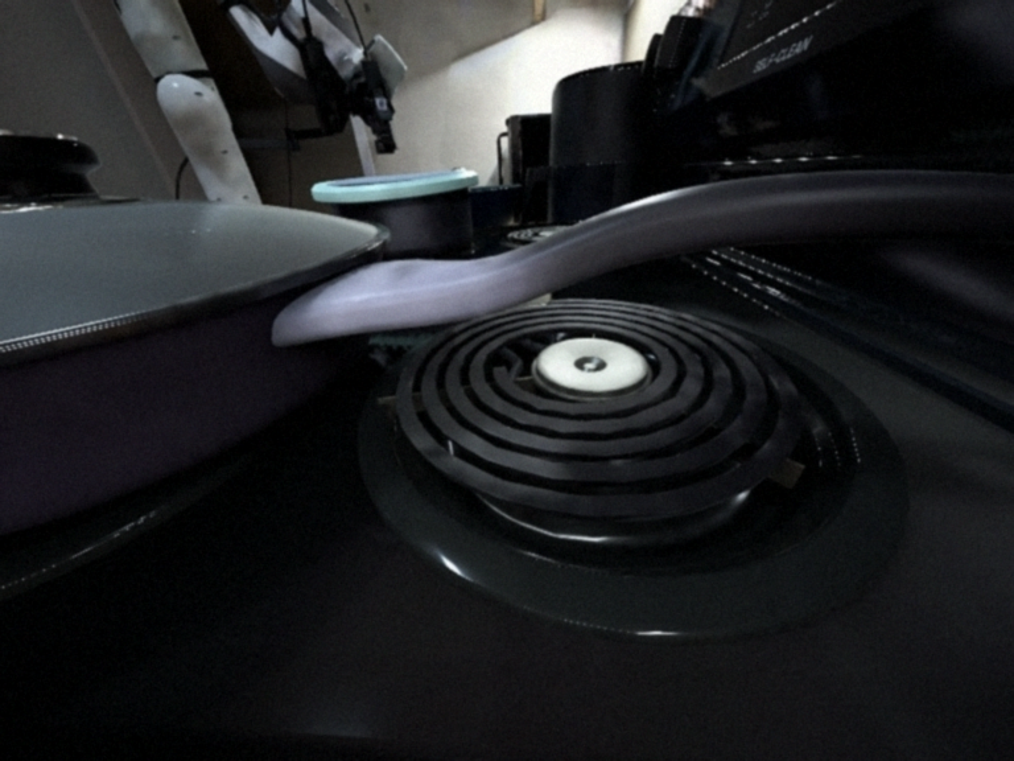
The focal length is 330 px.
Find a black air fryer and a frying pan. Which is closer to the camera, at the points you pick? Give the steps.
Black air fryer: pixel (605, 93), depth ≈ 56.9 cm
Frying pan: pixel (164, 379), depth ≈ 9.4 cm
Comparison: 9.4 < 56.9
Answer: frying pan
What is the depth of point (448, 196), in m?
0.423
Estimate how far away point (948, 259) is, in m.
0.168
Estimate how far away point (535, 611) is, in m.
0.085
